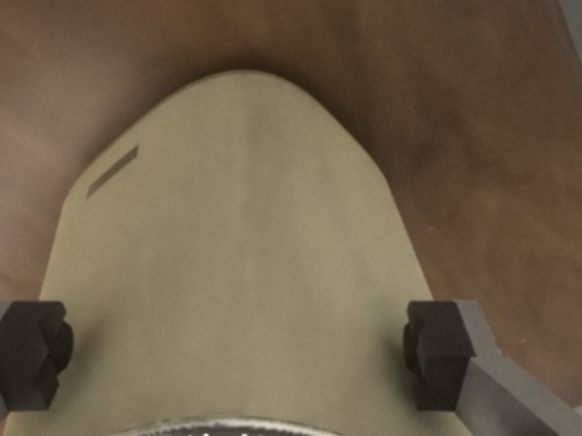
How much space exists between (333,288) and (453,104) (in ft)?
0.448

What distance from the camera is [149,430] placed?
0.328ft

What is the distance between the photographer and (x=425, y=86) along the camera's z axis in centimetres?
21.6

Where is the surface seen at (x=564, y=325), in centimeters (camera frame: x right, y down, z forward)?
(19.8, 7.6, 38.1)

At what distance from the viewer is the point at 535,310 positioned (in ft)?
1.183

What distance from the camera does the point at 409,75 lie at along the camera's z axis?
8.30 inches

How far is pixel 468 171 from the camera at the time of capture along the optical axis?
256 mm

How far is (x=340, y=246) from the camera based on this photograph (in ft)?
0.452

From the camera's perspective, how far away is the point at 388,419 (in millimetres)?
106

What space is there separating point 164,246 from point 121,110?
0.094 m

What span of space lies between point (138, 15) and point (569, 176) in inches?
8.95

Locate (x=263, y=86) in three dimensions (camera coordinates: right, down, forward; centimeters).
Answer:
(-1.0, -4.8, 18.2)

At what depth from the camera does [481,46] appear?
206 mm

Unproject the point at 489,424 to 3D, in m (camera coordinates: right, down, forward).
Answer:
(0.039, 0.040, 0.104)

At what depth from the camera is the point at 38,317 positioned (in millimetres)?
111
